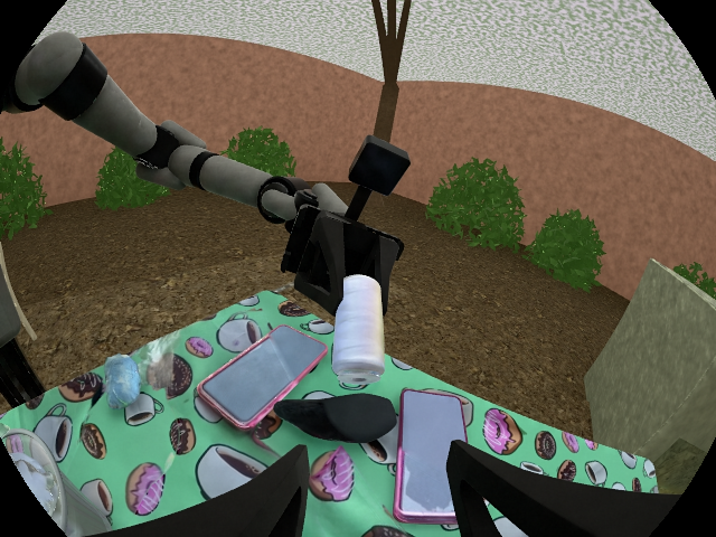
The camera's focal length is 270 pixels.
(1) Can you tell how far the phone at (239, 392) is from the camera? (in cm) Use a full sentence.
Solution: In this image, the depth of the phone at (239, 392) is roughly 25.7 cm.
(2) Can you tell how far pixel (316, 356) is from the camera? (in cm) Use a full sentence.
Solution: In this image, the depth of pixel (316, 356) is roughly 33.4 cm.
(3) Can you tell how far pixel (124, 107) is from the camera? (in cm) Use a full sentence.
Solution: In this image, the depth of pixel (124, 107) is roughly 23.5 cm.
(4) Can you tell how far the white thread spool at (355, 319) is from the camera? (in cm) Use a full sentence.
Solution: In this image, the depth of the white thread spool at (355, 319) is roughly 14.7 cm.
(5) Can you tell how far pixel (367, 260) is from the camera? (in cm) Use a full sentence.
Solution: In this image, the depth of pixel (367, 260) is roughly 23.3 cm.
